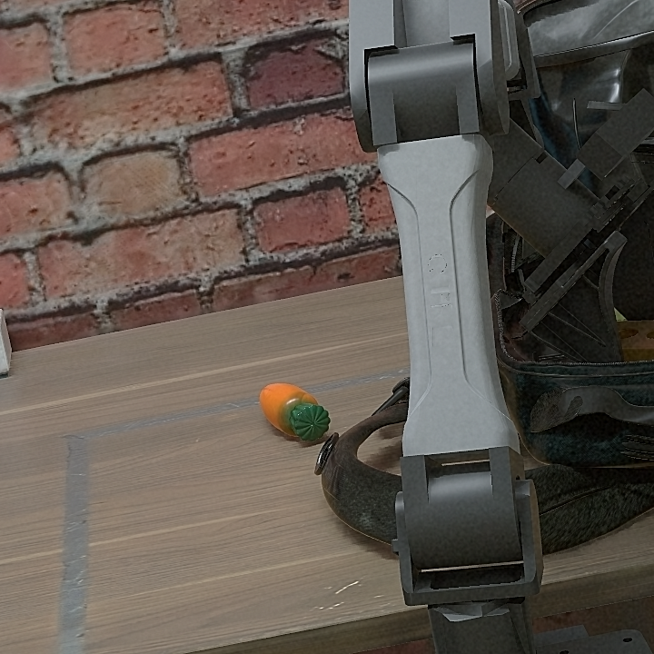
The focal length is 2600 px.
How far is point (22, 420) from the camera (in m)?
2.24
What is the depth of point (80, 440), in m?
2.16
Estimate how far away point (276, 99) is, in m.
2.37
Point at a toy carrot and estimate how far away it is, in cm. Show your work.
Location: (287, 414)
Edge pixels: (281, 430), (306, 392)
Size in pixels = sqrt((306 - 281)**2 + (430 - 392)**2) = 45 px
Actual size ~ 3.6 cm
Depth = focal length * actual size / size in pixels = 2600 * 3.6 / 45 = 208.0 cm
